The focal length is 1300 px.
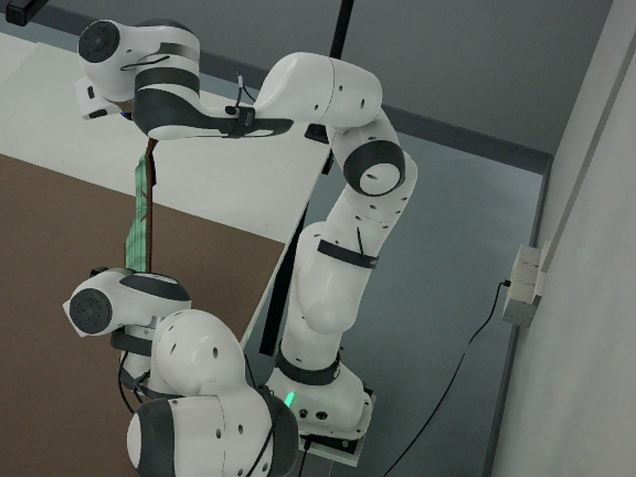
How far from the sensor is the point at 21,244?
2687 millimetres

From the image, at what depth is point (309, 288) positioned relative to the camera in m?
2.341

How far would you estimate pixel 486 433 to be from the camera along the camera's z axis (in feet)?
11.756

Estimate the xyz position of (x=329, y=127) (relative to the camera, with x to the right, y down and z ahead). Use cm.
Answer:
(2.0, -18.8, 221.1)

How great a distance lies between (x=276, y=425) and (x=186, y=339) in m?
0.164

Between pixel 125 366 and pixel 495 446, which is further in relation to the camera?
pixel 495 446

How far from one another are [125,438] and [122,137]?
93.3 cm

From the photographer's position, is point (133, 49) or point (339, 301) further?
point (339, 301)

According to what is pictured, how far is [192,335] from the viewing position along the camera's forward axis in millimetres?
1671

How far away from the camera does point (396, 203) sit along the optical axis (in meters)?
2.263

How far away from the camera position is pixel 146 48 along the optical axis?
1939 millimetres

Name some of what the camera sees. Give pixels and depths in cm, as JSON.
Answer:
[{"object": "folded checked cloth", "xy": [144, 214], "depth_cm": 232.1}]

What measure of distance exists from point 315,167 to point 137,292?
1203mm

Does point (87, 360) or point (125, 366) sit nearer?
point (125, 366)

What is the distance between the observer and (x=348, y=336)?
3.779 metres

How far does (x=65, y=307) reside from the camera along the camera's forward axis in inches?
82.15

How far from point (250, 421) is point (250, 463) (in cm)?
5.2

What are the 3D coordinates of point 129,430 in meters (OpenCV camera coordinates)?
(-0.234, 0.238, 1.608)
